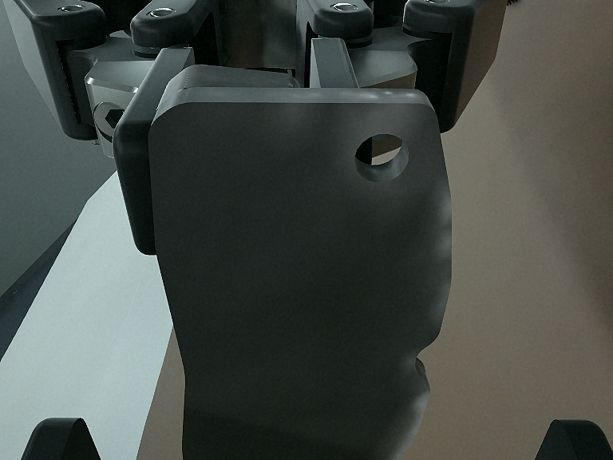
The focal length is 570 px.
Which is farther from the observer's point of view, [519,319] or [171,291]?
[519,319]

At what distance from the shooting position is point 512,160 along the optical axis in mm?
386

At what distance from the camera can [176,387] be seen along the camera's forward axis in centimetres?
55.4

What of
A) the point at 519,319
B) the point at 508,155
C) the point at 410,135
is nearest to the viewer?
the point at 410,135

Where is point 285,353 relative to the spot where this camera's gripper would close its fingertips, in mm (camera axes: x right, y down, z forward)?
(-5, -11, -11)

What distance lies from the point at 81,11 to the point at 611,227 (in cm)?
27.9

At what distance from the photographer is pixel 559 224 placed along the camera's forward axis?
0.32m

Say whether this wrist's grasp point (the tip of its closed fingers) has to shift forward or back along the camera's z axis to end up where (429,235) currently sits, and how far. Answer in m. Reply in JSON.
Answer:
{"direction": "back", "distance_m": 0.023}

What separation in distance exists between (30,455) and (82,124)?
0.222 ft

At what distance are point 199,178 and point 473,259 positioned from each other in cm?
31.3

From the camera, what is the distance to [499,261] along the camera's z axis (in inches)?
13.40

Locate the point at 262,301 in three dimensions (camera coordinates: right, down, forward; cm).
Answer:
(-0.6, 1.0, 8.2)

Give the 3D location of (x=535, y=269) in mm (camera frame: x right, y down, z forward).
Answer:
(128, 22, 317)

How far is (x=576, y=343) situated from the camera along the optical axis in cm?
27.3

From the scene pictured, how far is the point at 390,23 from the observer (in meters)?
0.16

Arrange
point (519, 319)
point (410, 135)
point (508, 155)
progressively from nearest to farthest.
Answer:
point (410, 135) → point (519, 319) → point (508, 155)

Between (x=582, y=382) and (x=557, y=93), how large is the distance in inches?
8.56

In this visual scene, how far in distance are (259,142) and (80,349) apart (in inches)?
35.35

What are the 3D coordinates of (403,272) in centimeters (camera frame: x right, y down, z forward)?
(1.4, 0.6, 8.0)

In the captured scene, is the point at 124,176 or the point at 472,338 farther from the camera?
the point at 472,338

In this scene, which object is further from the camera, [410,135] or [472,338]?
[472,338]

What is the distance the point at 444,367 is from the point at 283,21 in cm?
24.2

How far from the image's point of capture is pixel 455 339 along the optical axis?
1.084 feet

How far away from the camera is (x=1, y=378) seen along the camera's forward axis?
1169 millimetres

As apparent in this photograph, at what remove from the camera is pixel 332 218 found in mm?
74

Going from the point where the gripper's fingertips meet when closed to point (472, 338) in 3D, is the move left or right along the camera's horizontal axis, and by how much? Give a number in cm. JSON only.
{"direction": "right", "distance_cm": 9.2}

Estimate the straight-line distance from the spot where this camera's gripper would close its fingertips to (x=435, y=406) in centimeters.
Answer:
23.4
